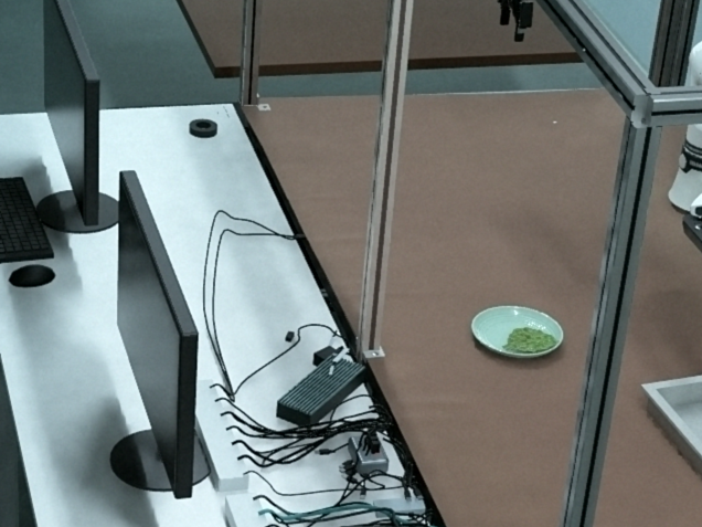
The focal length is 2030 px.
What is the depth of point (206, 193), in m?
4.848
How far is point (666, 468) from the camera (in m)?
4.052
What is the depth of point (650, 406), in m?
4.200
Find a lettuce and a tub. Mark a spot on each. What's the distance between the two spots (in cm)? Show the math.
Lettuce: at (517, 337), depth: about 439.3 cm
Tub: at (674, 397), depth: about 422.2 cm
Offset across the image: about 34.5 cm
Depth offset = 439.3 - 422.2 = 17.1 cm
Distance = sqrt(offset across the image^2 + depth offset^2) = sqrt(34.5^2 + 17.1^2) = 38.5 cm
